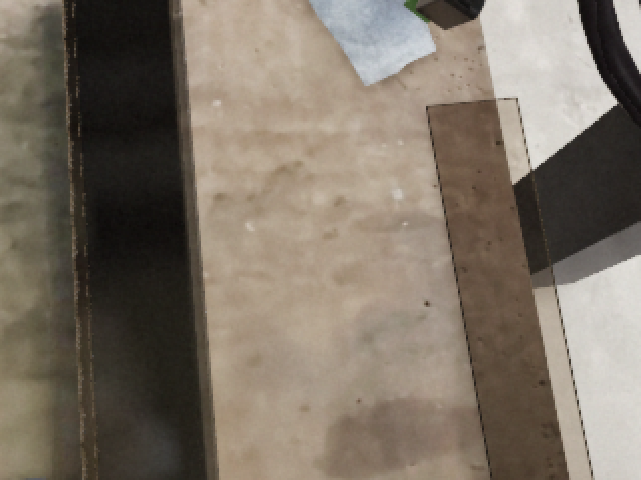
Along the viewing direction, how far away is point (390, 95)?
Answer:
990 mm
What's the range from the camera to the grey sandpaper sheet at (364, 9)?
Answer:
991 mm
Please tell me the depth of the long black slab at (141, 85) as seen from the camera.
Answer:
895 mm
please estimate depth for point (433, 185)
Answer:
979 mm
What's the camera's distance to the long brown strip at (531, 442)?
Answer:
943 mm
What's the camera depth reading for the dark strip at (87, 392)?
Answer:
856 mm
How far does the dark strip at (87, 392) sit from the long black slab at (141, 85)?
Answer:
248 mm
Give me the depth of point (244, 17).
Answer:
984 mm
